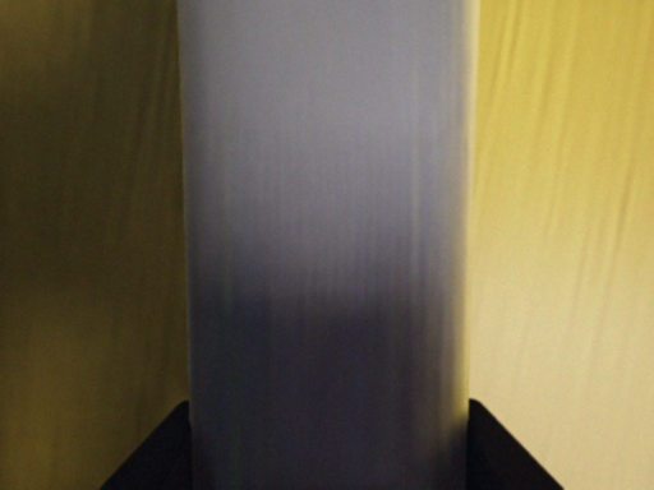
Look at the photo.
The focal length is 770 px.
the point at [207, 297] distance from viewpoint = 9.1 centimeters.
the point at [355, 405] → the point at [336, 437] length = 0.4 centimeters.
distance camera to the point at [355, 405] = 9.0 centimeters.
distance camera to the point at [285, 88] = 8.6 centimeters.
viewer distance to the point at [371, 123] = 8.6 centimeters.
